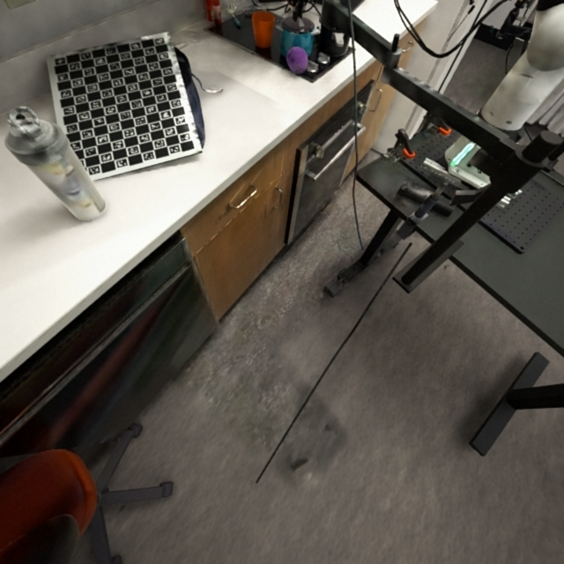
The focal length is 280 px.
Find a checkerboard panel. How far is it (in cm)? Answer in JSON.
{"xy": [102, 116], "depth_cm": 71.6}
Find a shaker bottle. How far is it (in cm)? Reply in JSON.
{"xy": [44, 139], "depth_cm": 46.8}
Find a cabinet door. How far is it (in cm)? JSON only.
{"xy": [225, 253], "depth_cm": 99.1}
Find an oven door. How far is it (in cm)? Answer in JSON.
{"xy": [308, 204], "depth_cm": 140.8}
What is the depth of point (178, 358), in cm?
113.3
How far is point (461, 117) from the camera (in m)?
0.420
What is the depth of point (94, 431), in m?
0.888
